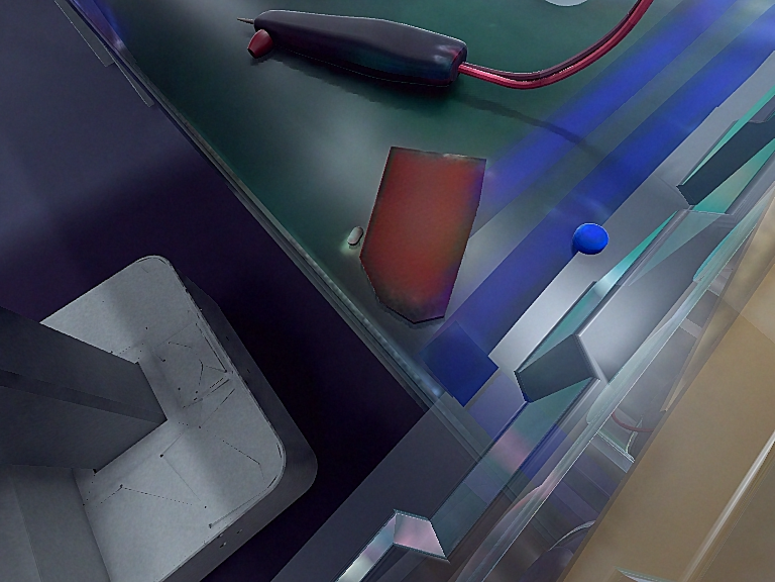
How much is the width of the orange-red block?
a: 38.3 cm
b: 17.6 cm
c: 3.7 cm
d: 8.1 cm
c
